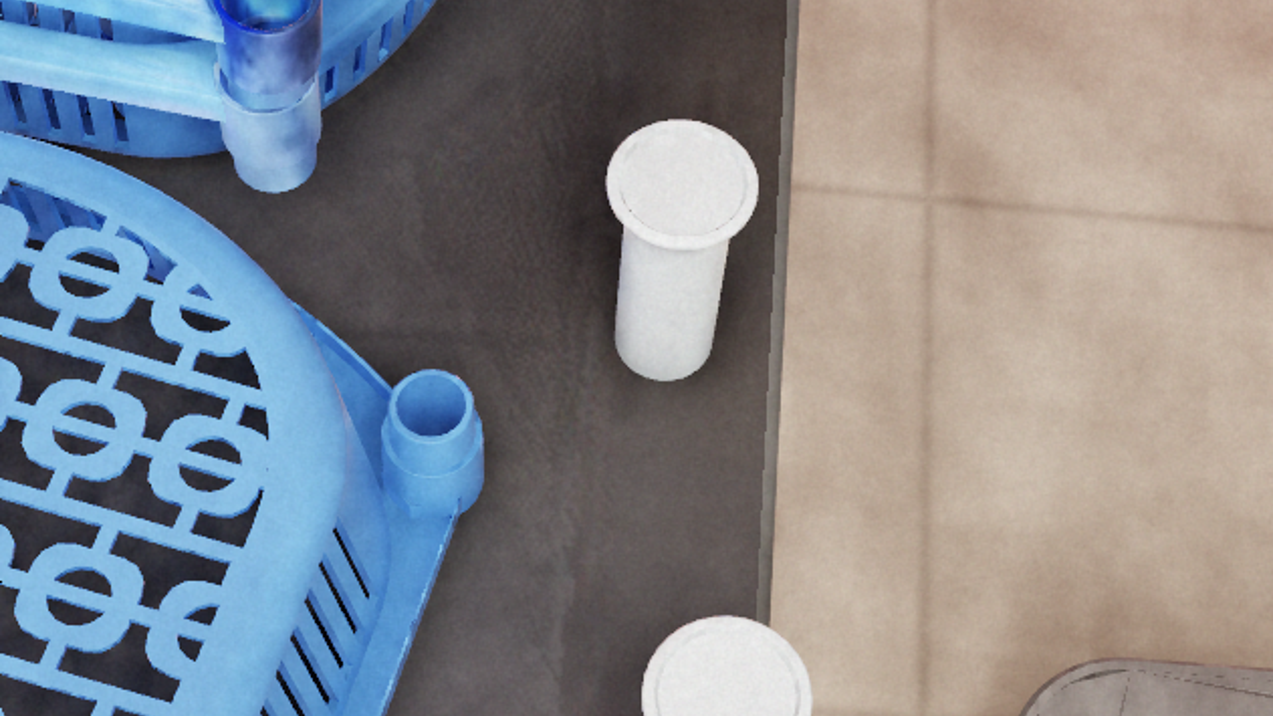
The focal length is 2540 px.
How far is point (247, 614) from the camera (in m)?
0.468
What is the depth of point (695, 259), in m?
0.526
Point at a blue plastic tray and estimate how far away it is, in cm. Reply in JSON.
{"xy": [323, 448], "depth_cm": 48.9}
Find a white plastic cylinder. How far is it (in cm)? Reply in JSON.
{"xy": [678, 182], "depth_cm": 52.1}
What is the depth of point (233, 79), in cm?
51.8
